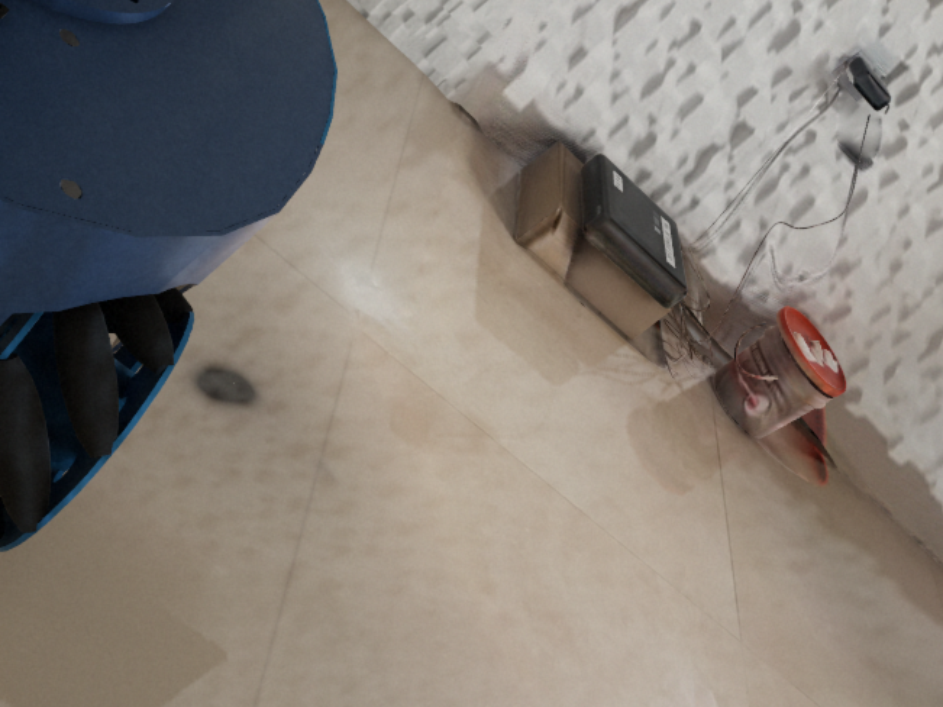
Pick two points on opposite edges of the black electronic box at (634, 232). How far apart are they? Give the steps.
Real span: about 20.1 cm
Edges: (581, 182), (686, 282)
Span in pixels = sqrt((686 - 581)^2 + (282 - 182)^2) = 145 px
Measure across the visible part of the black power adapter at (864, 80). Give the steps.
Real span: about 7.7 cm
Edges: (849, 62), (886, 105)
Span in pixels = sqrt((886 - 849)^2 + (105 - 62)^2) = 57 px
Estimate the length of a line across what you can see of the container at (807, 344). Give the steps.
Real span: about 15.4 cm
Edges: (782, 307), (840, 394)
Span in pixels = sqrt((840 - 782)^2 + (394 - 307)^2) = 105 px
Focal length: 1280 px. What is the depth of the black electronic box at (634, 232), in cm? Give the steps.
Distance = focal length * real span / span in pixels = 1280 * 20.1 / 145 = 177.4 cm
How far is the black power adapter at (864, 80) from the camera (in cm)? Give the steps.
Distance = focal length * real span / span in pixels = 1280 * 7.7 / 57 = 172.9 cm
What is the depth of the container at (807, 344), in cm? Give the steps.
Distance = focal length * real span / span in pixels = 1280 * 15.4 / 105 = 187.7 cm
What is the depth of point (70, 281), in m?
0.67
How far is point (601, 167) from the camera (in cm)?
177.8
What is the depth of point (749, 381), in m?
1.93
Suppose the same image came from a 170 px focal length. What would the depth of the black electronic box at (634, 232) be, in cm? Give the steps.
Distance = focal length * real span / span in pixels = 170 * 20.1 / 145 = 23.6 cm
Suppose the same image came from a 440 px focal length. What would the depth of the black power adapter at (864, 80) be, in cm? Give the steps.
Distance = focal length * real span / span in pixels = 440 * 7.7 / 57 = 59.4 cm
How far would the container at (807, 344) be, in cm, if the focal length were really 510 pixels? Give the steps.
Distance = focal length * real span / span in pixels = 510 * 15.4 / 105 = 74.8 cm
